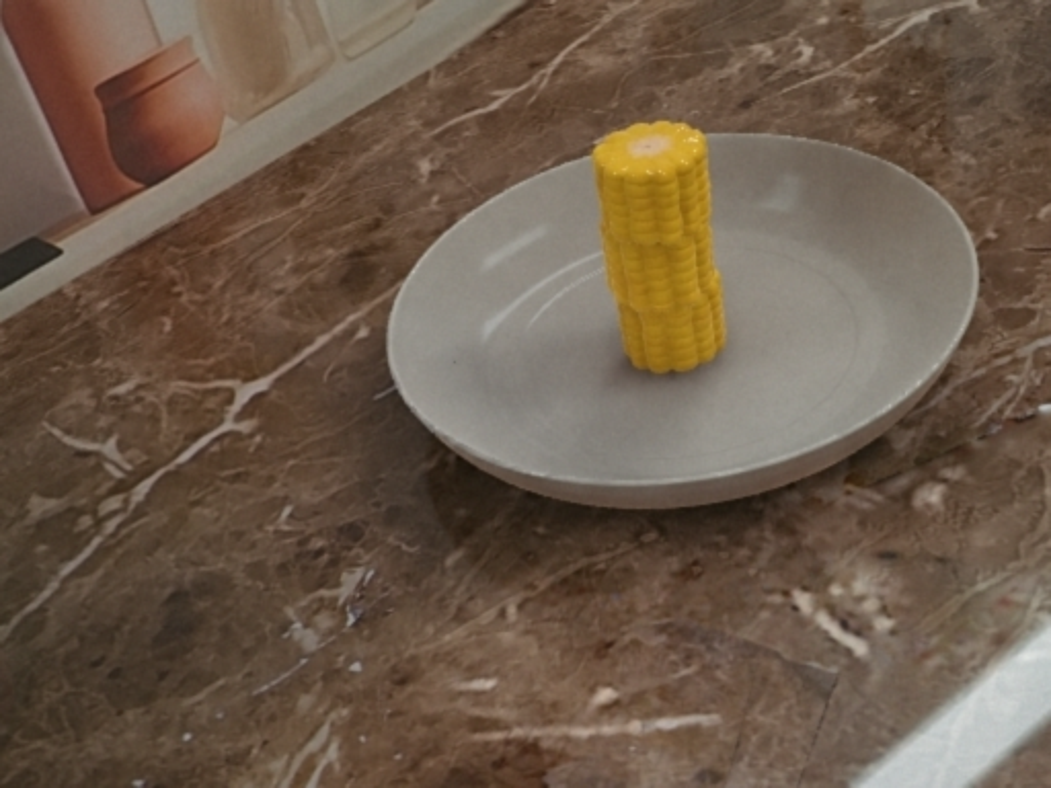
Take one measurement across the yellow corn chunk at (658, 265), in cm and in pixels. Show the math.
Actual size ≈ 4.5 cm
Edges: (605, 266), (713, 264)
Size in the image = √((713 − 605)² + (266 − 264)²) = 108 px
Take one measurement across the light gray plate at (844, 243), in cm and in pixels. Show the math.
Actual size ≈ 24.6 cm
Edges: (392, 377), (978, 268)
Size in the image = √((978 − 392)² + (377 − 268)²) = 596 px
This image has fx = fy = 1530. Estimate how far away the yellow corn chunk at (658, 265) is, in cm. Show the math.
Depth = focal length × actual size / size in the image = 1530 × 4.5 / 108 = 63.8 cm
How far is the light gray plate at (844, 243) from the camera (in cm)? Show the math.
Depth = focal length × actual size / size in the image = 1530 × 24.6 / 596 = 63.2 cm
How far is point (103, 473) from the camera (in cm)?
68.6
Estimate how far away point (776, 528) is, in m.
0.58
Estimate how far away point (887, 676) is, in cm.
51.4
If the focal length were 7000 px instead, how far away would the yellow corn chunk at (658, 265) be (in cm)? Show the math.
Depth = focal length × actual size / size in the image = 7000 × 4.5 / 108 = 291.7 cm
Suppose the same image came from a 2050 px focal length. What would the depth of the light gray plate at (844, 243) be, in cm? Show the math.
Depth = focal length × actual size / size in the image = 2050 × 24.6 / 596 = 84.6 cm
